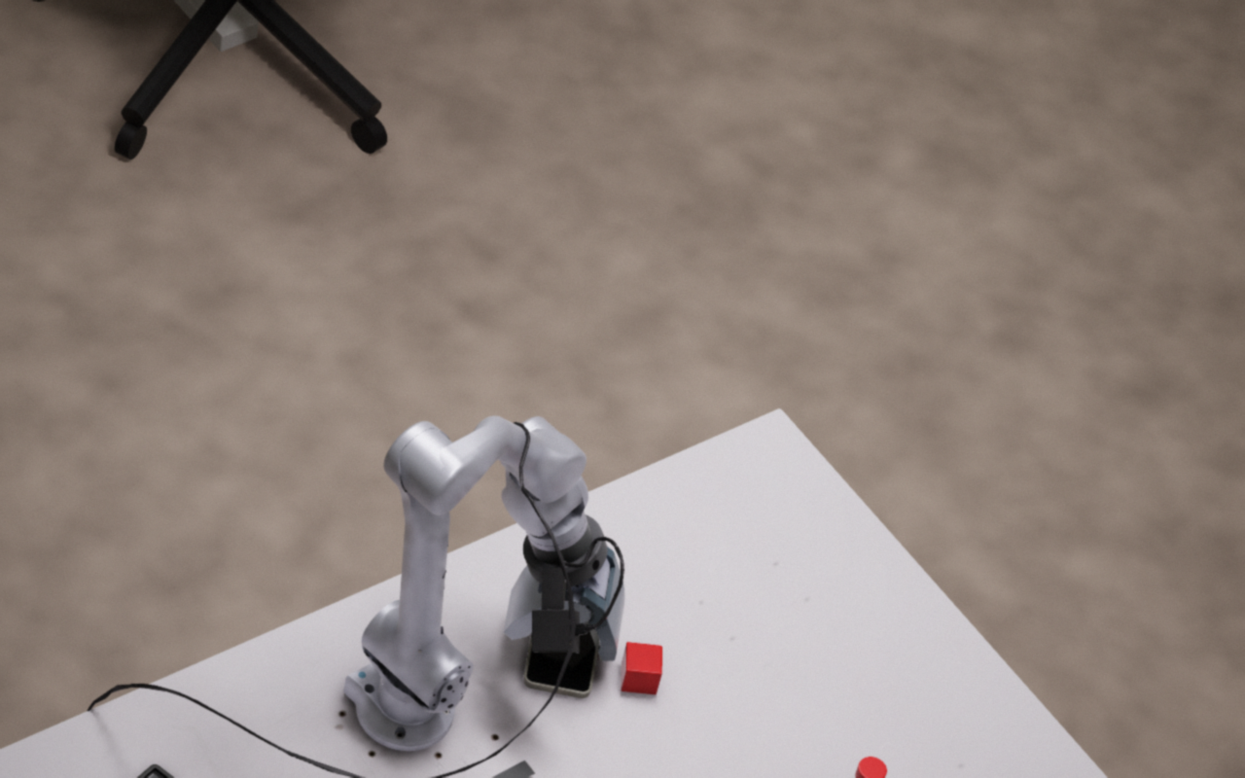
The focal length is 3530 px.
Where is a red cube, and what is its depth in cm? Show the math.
Position in the image: (642, 657)
Opposite edges: (639, 693), (644, 643)
Apparent size = √((644 − 639)² + (693 − 643)²) = 50 px
Real size ≈ 5.5 cm
Depth = focal length × real size / apparent size = 3530 × 5.5 / 50 = 388.3 cm
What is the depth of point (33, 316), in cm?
510.1
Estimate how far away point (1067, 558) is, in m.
5.11
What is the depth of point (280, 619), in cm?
481.4
